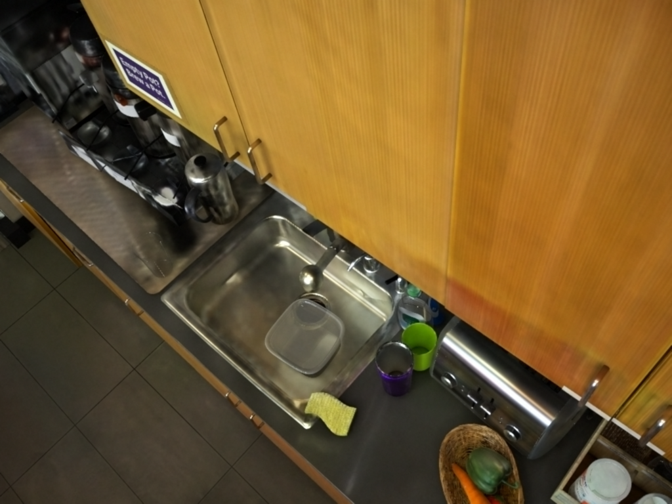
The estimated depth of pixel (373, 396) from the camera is 1.47 metres.
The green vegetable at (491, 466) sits 1.27 metres from the camera.
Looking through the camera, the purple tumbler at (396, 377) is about 1.34 metres away.
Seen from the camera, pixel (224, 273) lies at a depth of 1.78 metres.
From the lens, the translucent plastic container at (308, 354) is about 1.59 metres away.
